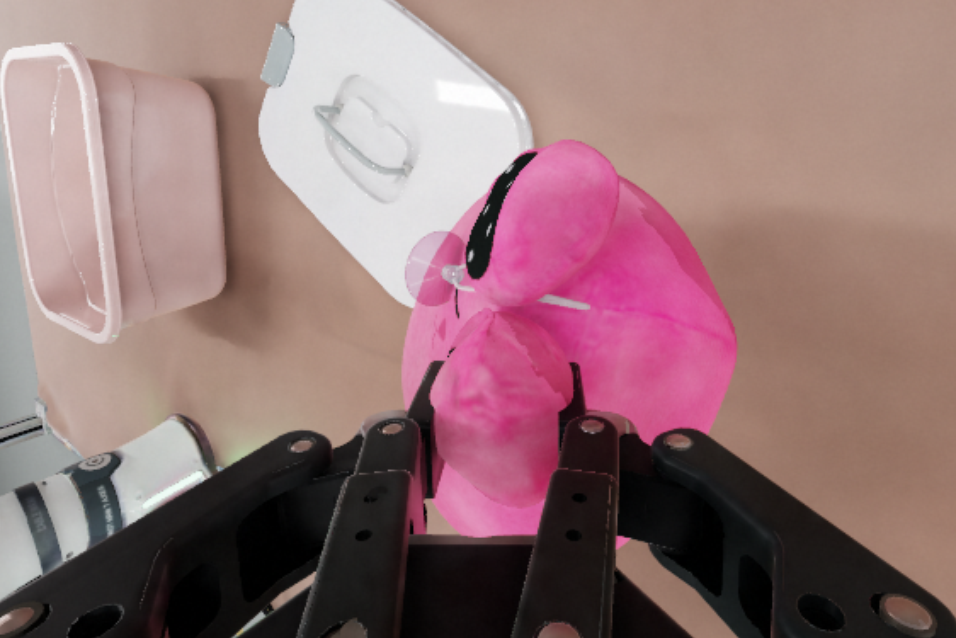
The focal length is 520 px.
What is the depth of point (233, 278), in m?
0.695
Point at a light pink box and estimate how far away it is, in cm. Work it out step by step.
Pixel: (155, 250)
Opposite edges: (102, 61), (137, 324)
Size in pixels = sqrt((137 - 102)^2 + (324 - 61)^2) = 265 px
Actual size: about 29.3 cm
Distance = focal length * actual size / size in pixels = 520 * 29.3 / 265 = 57.5 cm
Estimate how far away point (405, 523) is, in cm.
8.4
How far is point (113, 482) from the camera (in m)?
0.704
